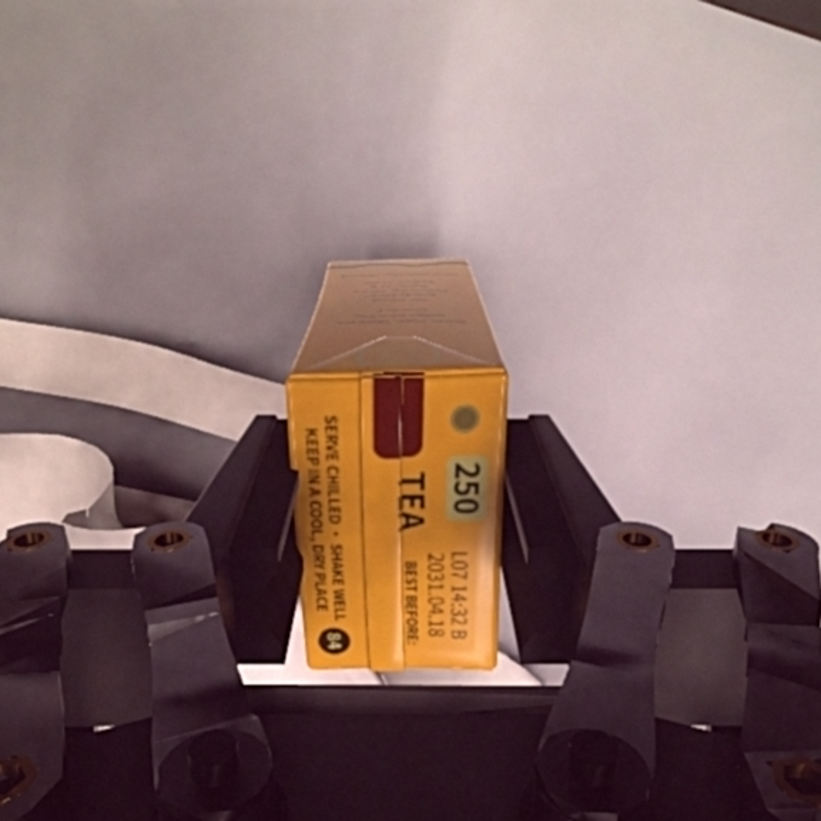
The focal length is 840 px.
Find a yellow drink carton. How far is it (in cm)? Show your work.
Location: (399, 508)
Opposite edges: (290, 464), (504, 464)
Size in the image = 504 - 290 = 214 px
Physical size: about 3.9 cm
Depth = focal length * physical size / size in the image = 840 * 3.9 / 214 = 15.3 cm
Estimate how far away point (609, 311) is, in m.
0.274
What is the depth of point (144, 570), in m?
0.113
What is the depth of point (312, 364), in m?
0.155
